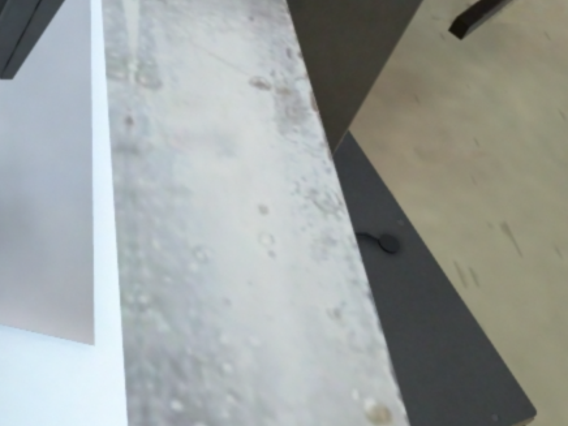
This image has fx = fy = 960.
[INFO] point (456, 394) z-depth: 1061 millimeters
[INFO] point (409, 231) z-depth: 1203 millimeters
[INFO] point (13, 422) z-depth: 307 millimeters
[INFO] point (39, 47) z-depth: 416 millimeters
[INFO] point (401, 323) z-depth: 1098 millimeters
[INFO] point (85, 68) z-depth: 418 millimeters
[INFO] camera depth of point (325, 29): 699 millimeters
